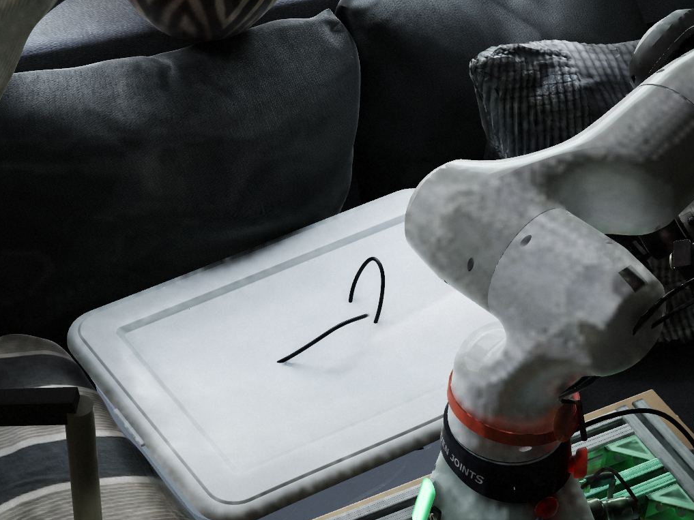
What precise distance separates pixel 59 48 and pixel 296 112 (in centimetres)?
33.5

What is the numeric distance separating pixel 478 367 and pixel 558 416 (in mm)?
85

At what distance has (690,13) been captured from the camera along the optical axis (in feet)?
5.386

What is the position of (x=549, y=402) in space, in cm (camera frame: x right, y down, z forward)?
(17.8, 12.6, 150.0)

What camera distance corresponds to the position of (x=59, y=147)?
85.85 inches

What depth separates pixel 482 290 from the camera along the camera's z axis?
4.729 feet

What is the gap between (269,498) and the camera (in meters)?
1.924

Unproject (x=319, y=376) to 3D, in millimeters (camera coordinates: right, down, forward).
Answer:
(-34, 144, 2095)

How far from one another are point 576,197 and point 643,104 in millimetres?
103

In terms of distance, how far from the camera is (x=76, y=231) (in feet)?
7.211

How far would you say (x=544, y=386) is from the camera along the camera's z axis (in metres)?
1.468

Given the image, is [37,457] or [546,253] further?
[37,457]

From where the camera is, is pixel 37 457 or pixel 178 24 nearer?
pixel 37 457

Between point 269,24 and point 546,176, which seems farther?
point 269,24

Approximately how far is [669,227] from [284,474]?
575mm

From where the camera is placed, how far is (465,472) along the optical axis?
1.570 meters

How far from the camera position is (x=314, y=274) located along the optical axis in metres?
2.246

